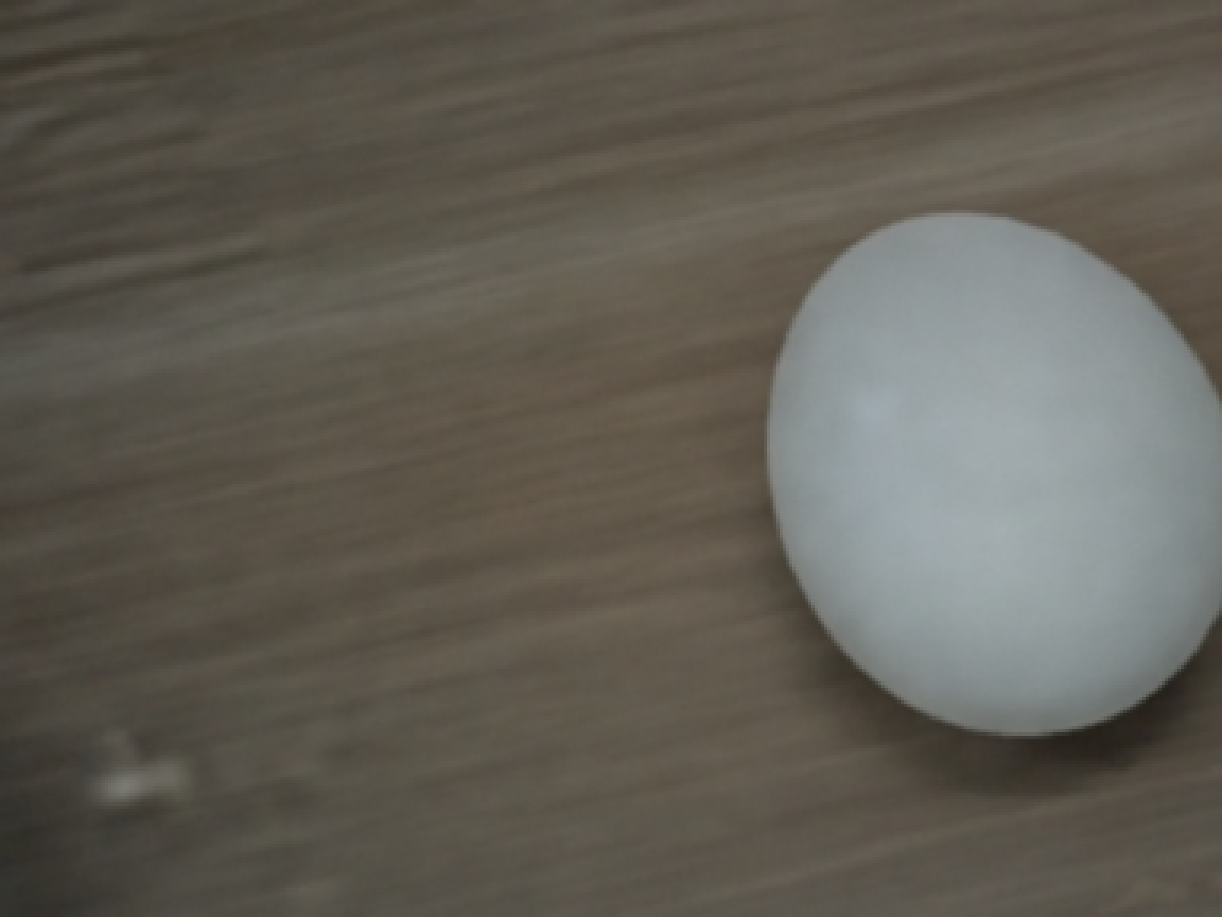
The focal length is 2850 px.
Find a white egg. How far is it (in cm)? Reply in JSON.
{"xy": [1070, 425], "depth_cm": 25.6}
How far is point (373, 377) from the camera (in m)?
0.313
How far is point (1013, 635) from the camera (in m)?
0.257
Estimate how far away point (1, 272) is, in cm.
32.1
